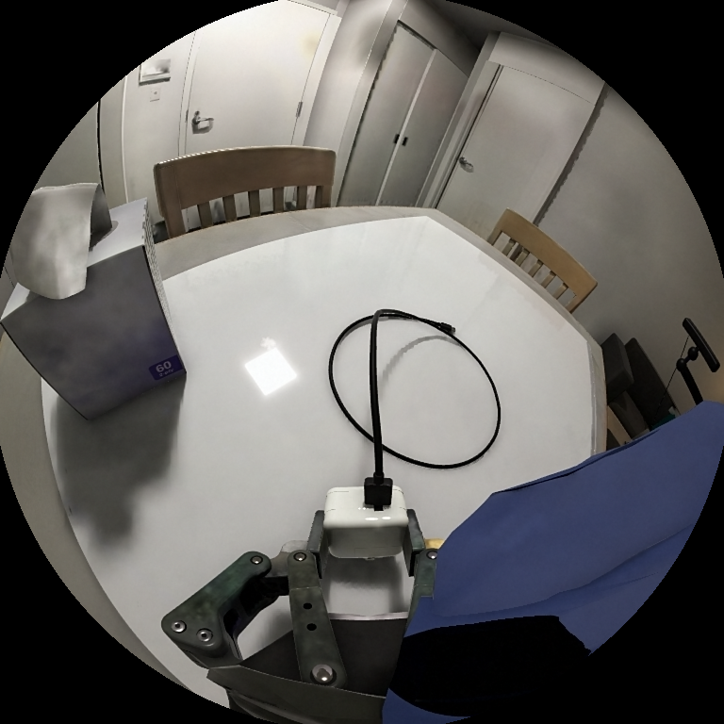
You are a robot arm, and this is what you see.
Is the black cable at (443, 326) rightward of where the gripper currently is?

yes

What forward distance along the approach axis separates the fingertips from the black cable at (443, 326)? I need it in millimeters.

193

